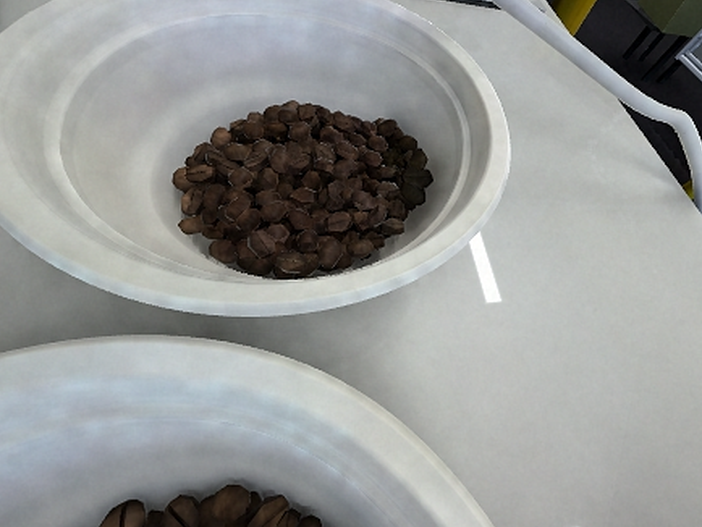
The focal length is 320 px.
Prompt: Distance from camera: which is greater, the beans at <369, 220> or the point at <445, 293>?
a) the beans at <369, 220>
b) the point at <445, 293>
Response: b

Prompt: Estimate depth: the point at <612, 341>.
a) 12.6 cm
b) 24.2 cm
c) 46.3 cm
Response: a

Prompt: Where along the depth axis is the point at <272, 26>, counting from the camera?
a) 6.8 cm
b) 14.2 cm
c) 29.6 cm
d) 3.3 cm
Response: b

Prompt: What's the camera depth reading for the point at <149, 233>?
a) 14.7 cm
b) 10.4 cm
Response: b

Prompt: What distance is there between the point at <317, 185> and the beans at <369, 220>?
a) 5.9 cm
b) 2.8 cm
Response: b

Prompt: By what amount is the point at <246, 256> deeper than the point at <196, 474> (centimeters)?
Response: 2.1 cm.

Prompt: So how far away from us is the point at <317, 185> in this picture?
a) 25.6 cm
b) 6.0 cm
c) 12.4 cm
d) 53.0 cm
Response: c

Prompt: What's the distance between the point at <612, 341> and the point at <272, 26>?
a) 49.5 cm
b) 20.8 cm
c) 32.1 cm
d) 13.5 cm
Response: b

